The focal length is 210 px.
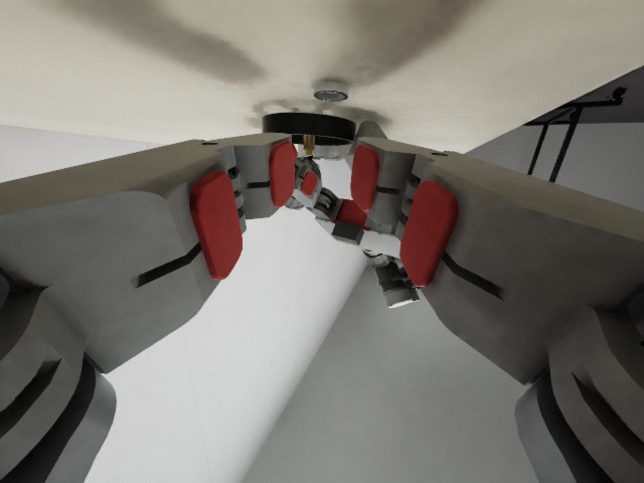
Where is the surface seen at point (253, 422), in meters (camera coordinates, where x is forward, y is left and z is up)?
(1.396, 0.448, -1.174)

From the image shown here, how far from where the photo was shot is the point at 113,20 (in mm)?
77

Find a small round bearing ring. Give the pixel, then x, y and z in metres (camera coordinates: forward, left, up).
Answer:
(325, 90), at (0.120, -0.002, 0.084)

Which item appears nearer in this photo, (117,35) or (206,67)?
(117,35)

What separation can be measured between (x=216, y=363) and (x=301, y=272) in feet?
2.71

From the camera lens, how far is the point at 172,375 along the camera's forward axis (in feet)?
2.62

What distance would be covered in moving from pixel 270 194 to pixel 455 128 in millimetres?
218

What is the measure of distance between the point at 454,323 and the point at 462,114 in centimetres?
18.1

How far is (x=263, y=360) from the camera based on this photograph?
138.1 cm

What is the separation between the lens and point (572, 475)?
31 millimetres

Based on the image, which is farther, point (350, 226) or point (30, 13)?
point (350, 226)

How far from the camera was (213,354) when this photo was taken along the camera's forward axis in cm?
97.4

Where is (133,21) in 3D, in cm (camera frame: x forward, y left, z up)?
(7.7, 6.8, 7.9)

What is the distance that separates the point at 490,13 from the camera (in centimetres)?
6.4

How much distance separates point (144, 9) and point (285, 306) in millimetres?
1572

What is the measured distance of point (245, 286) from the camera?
109.2 centimetres

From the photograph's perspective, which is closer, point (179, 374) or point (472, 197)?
point (472, 197)

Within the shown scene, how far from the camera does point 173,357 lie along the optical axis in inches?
31.15
